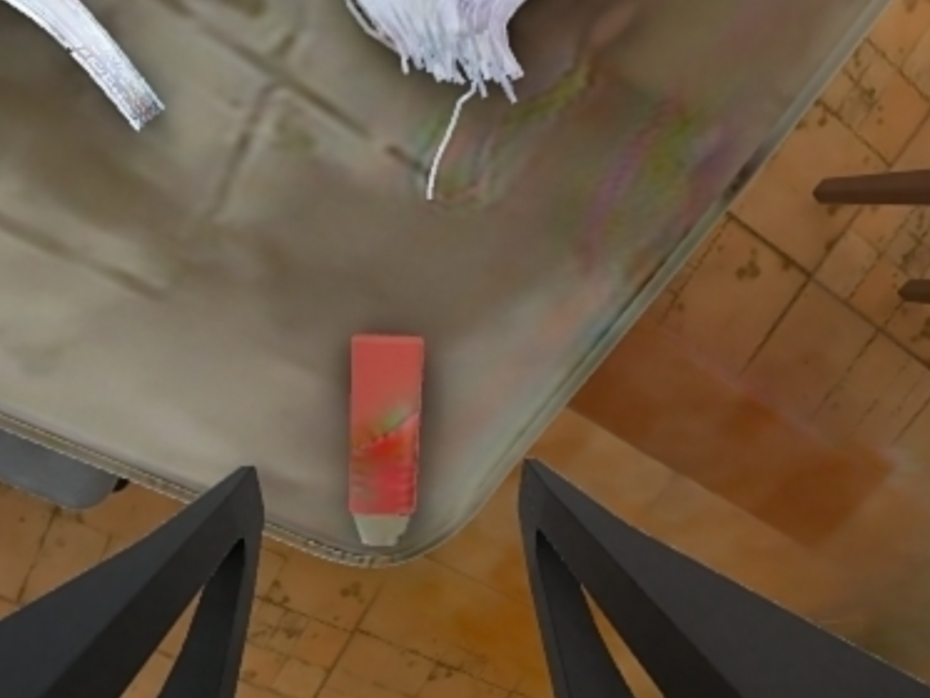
Along the gripper's forward direction, how far do the fingertips have left to the spot at (502, 1)? Answer: 97 millimetres
The red rectangular block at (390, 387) — how far ahead of the fingertips along the approach axis? Answer: 73 millimetres
Say whether the spot at (502, 1) is left of the gripper. Answer: no
Would the tool's pointing direction hit within 10 millimetres of the red rectangular block? Answer: no
